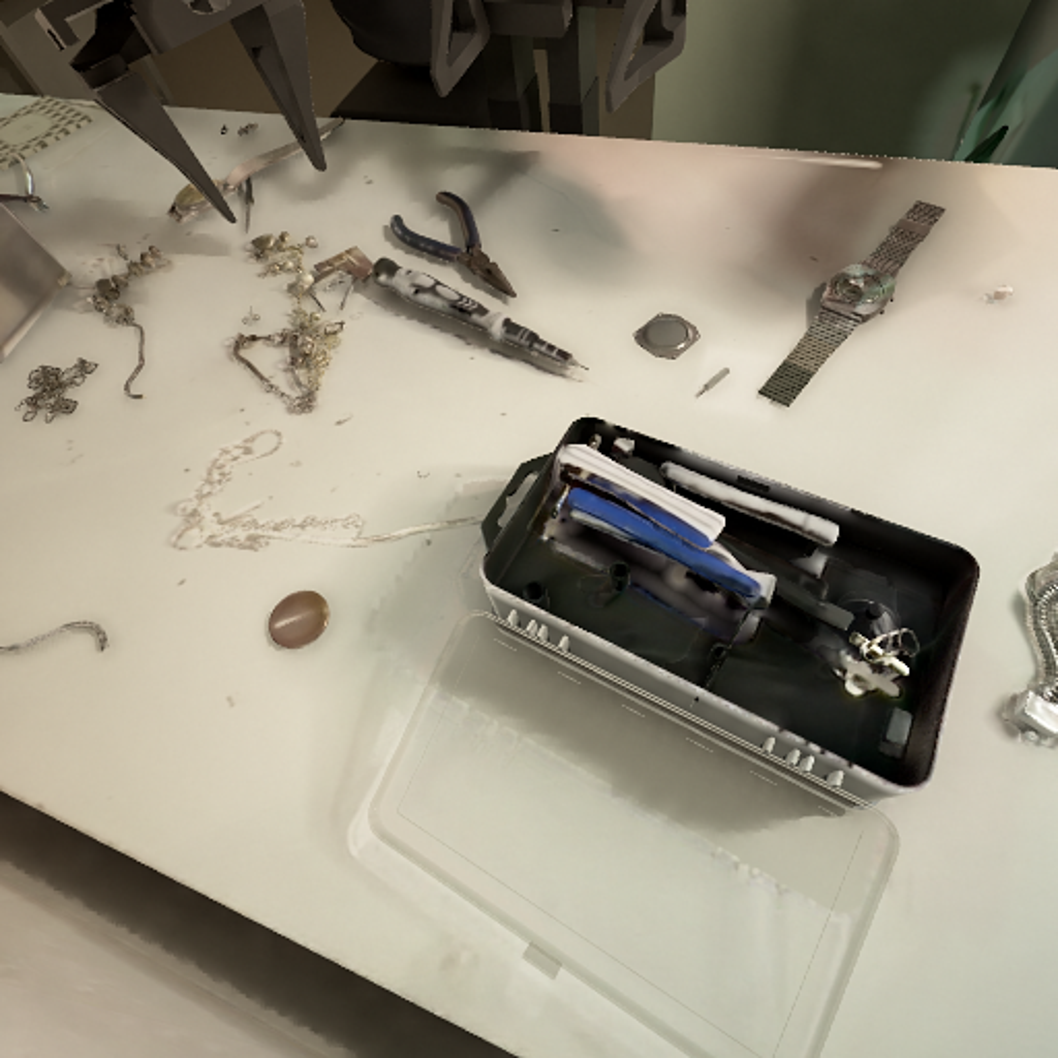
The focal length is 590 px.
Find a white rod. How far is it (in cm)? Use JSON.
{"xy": [819, 525], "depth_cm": 22.3}
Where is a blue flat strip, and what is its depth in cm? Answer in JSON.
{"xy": [736, 577], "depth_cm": 21.2}
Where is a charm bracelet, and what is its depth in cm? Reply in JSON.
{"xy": [308, 348], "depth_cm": 35.4}
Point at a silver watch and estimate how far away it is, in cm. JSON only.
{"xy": [842, 310], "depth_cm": 31.8}
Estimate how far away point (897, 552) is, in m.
0.22
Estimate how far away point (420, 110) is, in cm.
119.0
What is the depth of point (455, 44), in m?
0.36
